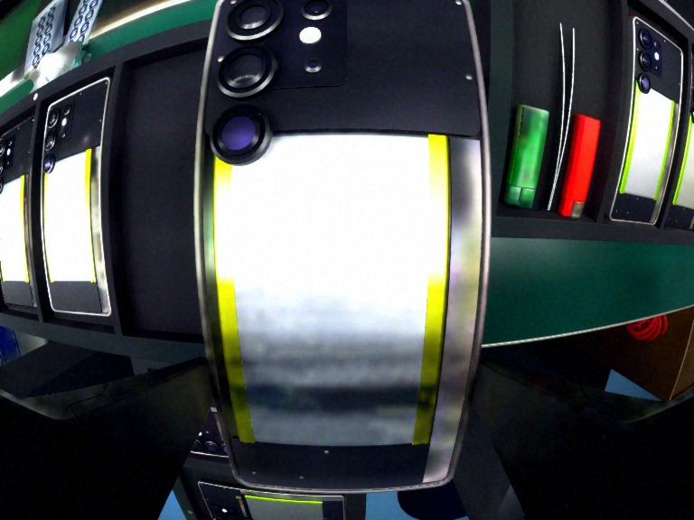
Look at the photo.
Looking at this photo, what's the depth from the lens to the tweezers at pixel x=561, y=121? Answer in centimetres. around 14.1 cm
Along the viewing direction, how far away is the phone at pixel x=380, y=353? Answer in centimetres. around 7.7 cm
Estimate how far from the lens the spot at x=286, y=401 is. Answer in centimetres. around 7.8 cm
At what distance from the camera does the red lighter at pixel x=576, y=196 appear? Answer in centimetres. around 16.3 cm
